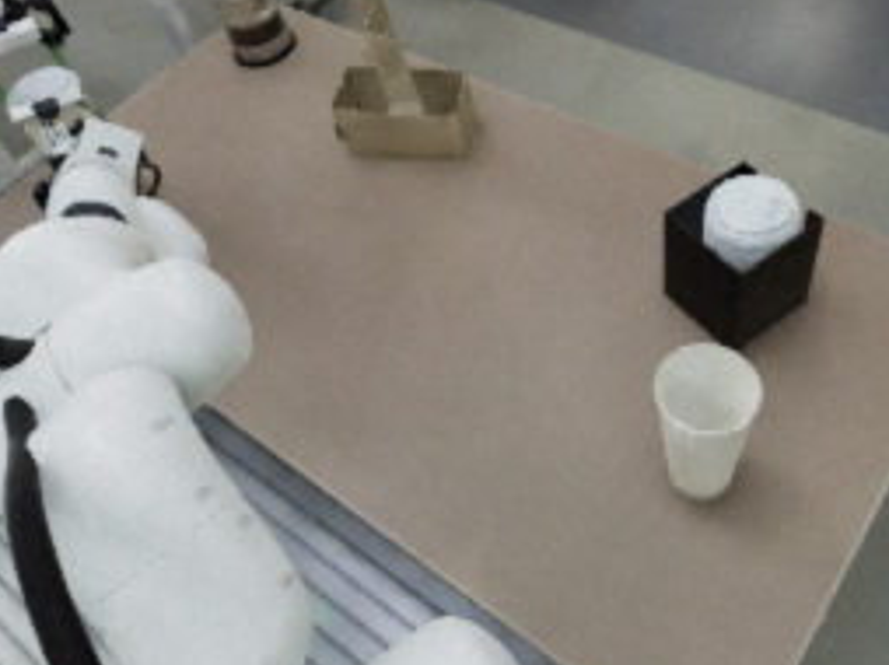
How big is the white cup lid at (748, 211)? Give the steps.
Physical size ≈ 8.9 cm
Endpoints: (707, 211), (800, 211)
Apparent size = 800 − 707 = 93 px
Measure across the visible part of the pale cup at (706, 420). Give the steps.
Physical size ≈ 9.1 cm
Endpoints: (661, 429), (758, 410)
Apparent size = √((758 − 661)² + (429 − 410)²) = 99 px
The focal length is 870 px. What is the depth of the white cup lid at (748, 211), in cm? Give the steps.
Depth = focal length × physical size ÷ apparent size = 870 × 8.9 ÷ 93 = 83.3 cm
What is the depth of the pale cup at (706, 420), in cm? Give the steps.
Depth = focal length × physical size ÷ apparent size = 870 × 9.1 ÷ 99 = 80.0 cm
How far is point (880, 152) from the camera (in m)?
2.281
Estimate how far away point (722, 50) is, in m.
2.617
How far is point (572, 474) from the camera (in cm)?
88.3
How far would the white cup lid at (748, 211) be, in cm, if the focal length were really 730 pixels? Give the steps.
Depth = focal length × physical size ÷ apparent size = 730 × 8.9 ÷ 93 = 69.9 cm
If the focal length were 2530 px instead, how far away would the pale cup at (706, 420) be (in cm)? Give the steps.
Depth = focal length × physical size ÷ apparent size = 2530 × 9.1 ÷ 99 = 232.6 cm
